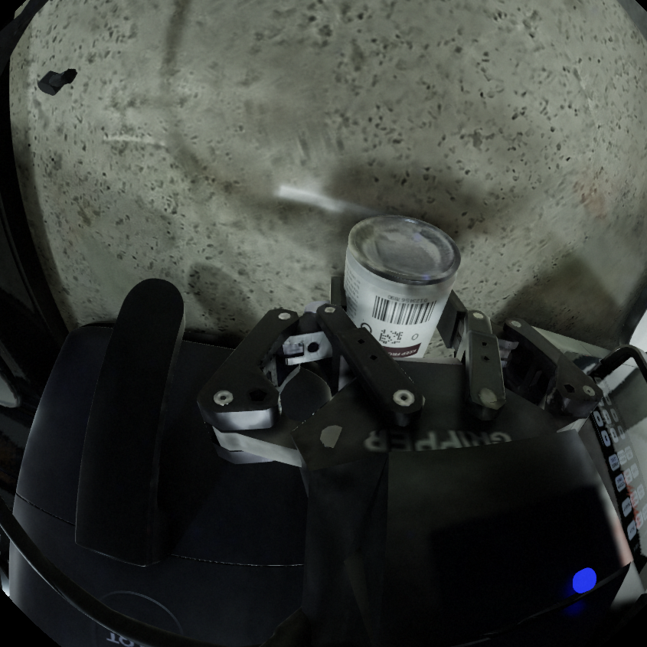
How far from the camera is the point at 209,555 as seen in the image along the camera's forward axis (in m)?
0.117

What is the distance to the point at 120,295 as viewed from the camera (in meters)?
0.183

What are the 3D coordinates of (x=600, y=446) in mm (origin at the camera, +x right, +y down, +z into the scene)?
(163, 76, 112)

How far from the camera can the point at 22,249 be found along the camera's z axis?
0.436 ft

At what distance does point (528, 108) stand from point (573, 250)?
118mm

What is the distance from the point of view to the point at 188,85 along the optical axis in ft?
0.297

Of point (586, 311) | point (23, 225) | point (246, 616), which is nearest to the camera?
point (246, 616)

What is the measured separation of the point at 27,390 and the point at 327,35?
0.391m

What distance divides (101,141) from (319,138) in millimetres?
113

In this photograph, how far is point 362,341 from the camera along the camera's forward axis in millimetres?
98

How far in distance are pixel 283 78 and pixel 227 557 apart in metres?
0.230

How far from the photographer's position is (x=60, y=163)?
0.341 ft

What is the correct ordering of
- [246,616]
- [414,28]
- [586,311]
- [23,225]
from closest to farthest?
[414,28]
[246,616]
[23,225]
[586,311]

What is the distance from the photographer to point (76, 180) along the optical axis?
114 millimetres

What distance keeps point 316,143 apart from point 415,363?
102 mm

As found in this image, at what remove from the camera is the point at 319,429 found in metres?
0.077

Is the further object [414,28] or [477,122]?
[477,122]

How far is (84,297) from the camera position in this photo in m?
0.182

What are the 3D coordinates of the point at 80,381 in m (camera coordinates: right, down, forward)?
(-0.164, 0.041, 0.152)

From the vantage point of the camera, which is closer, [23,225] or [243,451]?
[243,451]

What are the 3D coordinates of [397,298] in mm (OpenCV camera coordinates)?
(30, -10, 118)

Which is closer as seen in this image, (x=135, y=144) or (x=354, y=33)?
(x=354, y=33)

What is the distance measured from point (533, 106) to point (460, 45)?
49 mm
